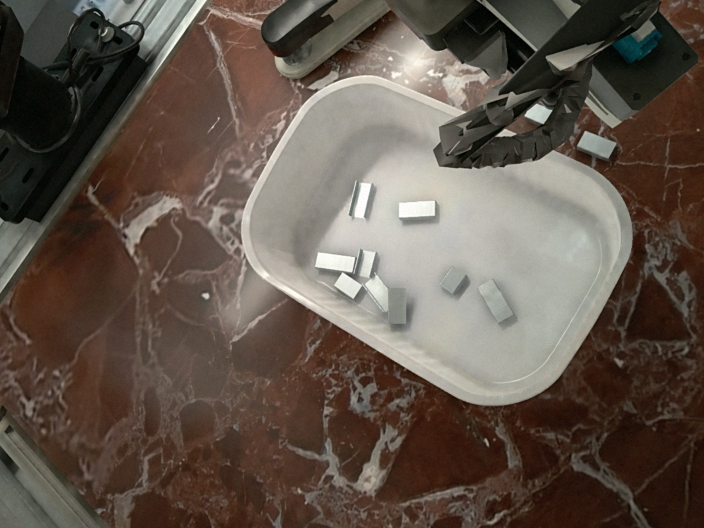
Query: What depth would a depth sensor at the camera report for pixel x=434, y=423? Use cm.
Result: 49.2cm
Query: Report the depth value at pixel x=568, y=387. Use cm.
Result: 46.8cm
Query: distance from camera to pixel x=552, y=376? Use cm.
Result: 41.0cm
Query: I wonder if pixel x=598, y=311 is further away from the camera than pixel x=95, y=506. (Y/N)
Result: N
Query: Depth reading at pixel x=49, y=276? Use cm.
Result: 63.5cm
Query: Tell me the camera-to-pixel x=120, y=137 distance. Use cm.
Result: 64.2cm
